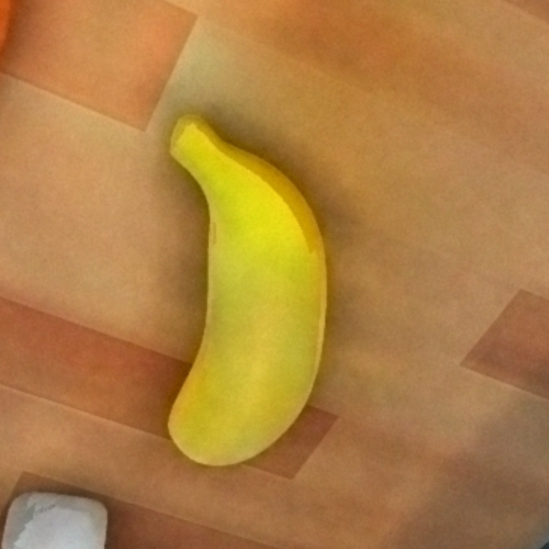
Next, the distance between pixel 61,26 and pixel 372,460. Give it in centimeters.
15.9 cm
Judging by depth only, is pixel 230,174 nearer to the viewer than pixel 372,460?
Yes
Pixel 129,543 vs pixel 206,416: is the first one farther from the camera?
Yes
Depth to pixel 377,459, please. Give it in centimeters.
32.5 cm
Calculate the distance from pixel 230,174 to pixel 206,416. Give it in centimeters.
6.7 cm
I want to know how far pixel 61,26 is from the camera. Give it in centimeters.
24.1 cm
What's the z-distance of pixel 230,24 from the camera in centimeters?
24.3 cm
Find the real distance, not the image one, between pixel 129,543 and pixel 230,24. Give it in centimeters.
17.9 cm
